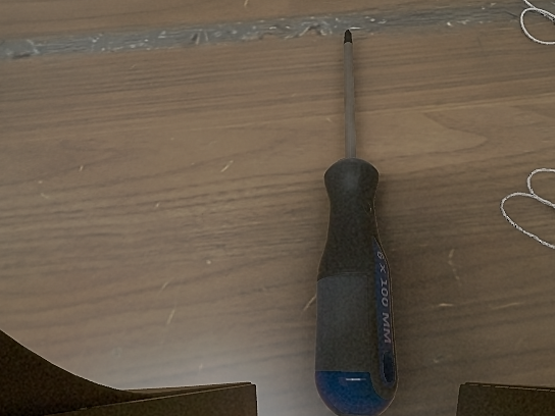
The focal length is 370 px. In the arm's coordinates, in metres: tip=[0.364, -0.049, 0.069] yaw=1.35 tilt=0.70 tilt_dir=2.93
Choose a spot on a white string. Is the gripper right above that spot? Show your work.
White string: at (552, 170)
Going straight down, the gripper lands at: (346, 387)
Error right in the image ≈ 0.121 m
Error up in the image ≈ 0.105 m
Image right, in the arm's axes = (cos(yaw), sin(yaw)) = (cos(1.35), sin(1.35)) = (0.219, 0.976)
Image up, in the arm's axes = (-sin(yaw), cos(yaw)) = (-0.976, 0.219)
Move = error right · image right + error up · image up = 0.121 · (0.219, 0.976) + 0.105 · (-0.976, 0.219) = (-0.076, 0.141) m
Target = tip + move = (0.364, -0.049) + (-0.076, 0.141) = (0.288, 0.092) m
Distance to move = √((-0.076)² + 0.141²) = 0.160 m
Lined up (within 0.02 m)? 0.160 ≥ 0.02, so no
